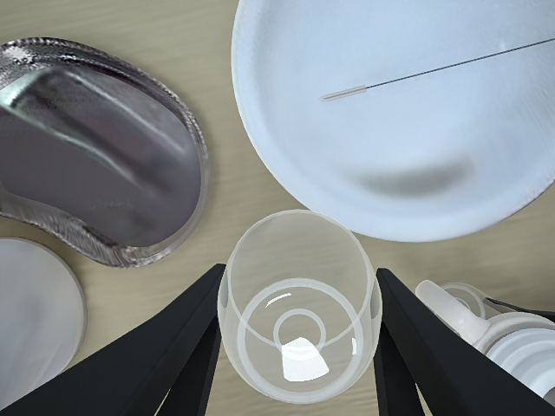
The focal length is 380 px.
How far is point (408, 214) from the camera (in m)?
0.213
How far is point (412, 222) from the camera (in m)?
0.209
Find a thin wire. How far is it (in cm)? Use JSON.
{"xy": [330, 97], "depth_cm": 25.4}
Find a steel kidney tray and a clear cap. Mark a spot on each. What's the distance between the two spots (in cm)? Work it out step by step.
Steel kidney tray: pixel (106, 189), depth ≈ 27.5 cm
Clear cap: pixel (305, 321), depth ≈ 7.8 cm
Offset in the image plane ≈ 13.4 cm
Depth offset = 27.5 - 7.8 = 19.7 cm
Total distance = √(offset in the image plane² + depth offset²) = √(13.4² + 19.7²) = 23.8 cm
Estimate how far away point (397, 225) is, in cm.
20.9
